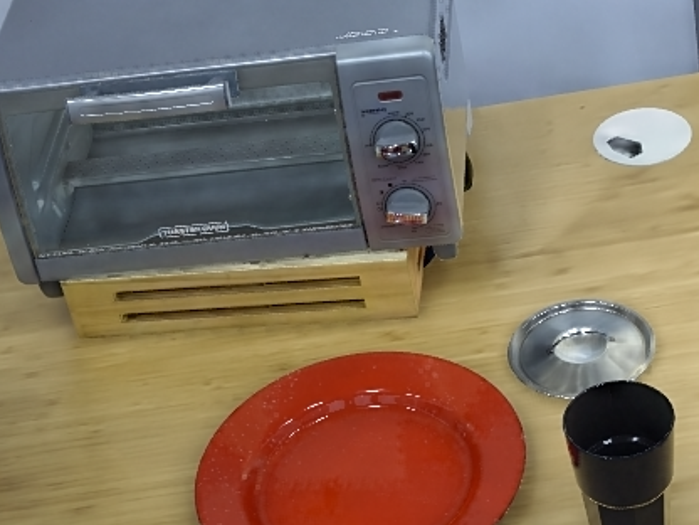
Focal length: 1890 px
[request] Depth estimate for the grey toaster oven near (313, 74), please. Roughly is fine.
[reply] It's 1.5 m away.
[request] The silver pot lid near (580, 337) and the black cup near (614, 466): which is further from the camera?
[reply] The silver pot lid is further.
[request] The wooden stand near (96, 308) vs the point at (478, 31): is the first one farther from the camera? Answer yes or no.
[reply] No
[request] The red plate near (377, 515): less than 0.9 m from camera? Answer yes or no.
[reply] No
[request] how far the point at (684, 246) from the red plate near (377, 515)
Roughly is fine.
[reply] That's roughly 0.4 m.
